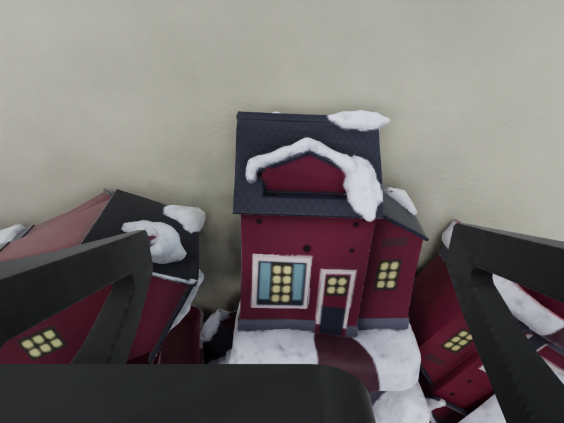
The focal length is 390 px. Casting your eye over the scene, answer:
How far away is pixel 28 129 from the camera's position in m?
0.197

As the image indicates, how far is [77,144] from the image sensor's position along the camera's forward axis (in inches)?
7.87

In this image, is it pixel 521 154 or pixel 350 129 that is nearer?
pixel 350 129

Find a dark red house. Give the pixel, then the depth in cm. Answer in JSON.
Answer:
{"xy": [298, 305], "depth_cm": 17.8}

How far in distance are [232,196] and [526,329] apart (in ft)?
0.518

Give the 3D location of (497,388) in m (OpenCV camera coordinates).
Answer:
(0.051, 0.041, 0.091)

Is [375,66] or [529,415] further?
[375,66]

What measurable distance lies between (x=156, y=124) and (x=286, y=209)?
0.088m

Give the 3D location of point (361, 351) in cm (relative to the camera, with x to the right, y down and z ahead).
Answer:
(3.6, 6.4, 17.7)

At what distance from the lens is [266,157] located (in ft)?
0.500

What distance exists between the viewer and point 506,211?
21.8cm

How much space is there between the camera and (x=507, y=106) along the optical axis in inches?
7.55

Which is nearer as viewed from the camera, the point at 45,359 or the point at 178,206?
the point at 45,359

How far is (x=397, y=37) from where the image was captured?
17.8cm

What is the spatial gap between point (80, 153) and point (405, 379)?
0.193 metres

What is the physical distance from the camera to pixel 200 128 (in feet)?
0.644

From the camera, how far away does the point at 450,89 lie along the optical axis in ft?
0.617
